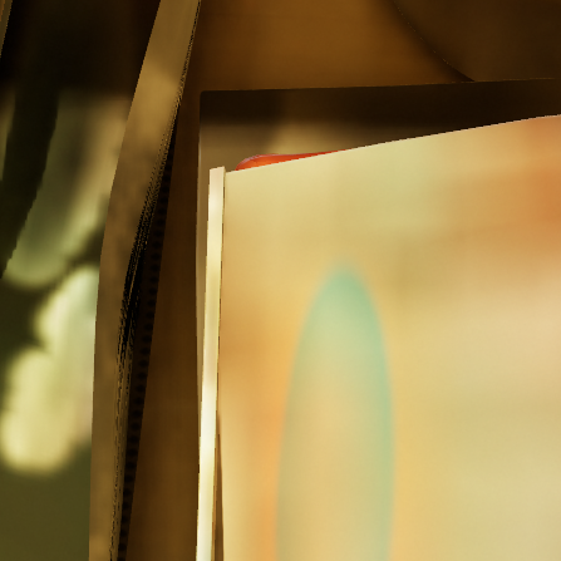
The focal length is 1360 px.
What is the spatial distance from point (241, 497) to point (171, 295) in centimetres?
10.7

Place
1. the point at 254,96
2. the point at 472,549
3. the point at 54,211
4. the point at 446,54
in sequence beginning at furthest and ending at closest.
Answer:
1. the point at 446,54
2. the point at 254,96
3. the point at 54,211
4. the point at 472,549

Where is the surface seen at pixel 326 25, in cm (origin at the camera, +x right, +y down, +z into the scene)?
(1.2, -6.4, 34.4)

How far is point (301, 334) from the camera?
21.1cm

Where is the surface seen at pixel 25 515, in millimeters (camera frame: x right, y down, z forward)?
(-43, 40, 230)

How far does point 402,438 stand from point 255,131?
10.7 cm

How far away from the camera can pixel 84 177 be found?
0.863 ft

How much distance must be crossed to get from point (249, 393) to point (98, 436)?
4.7cm

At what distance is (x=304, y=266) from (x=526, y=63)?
0.419ft

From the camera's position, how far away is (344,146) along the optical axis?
11.43 inches

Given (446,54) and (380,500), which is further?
(446,54)

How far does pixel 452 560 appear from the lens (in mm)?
200

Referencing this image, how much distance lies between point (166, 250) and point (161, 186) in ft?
0.053

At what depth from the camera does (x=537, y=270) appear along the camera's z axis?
0.210 m

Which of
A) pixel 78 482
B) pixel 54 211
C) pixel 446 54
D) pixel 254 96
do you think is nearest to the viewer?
pixel 78 482

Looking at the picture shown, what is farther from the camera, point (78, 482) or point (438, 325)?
point (78, 482)

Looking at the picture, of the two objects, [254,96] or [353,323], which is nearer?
[353,323]

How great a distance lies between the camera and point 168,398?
29.9 cm

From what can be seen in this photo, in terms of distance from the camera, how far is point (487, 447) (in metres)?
0.202

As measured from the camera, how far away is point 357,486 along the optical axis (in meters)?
0.206

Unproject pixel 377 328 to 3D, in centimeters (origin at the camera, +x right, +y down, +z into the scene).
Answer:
(1.5, 0.7, 21.0)

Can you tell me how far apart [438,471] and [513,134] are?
0.056 meters

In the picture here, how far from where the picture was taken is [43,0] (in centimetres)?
27.3
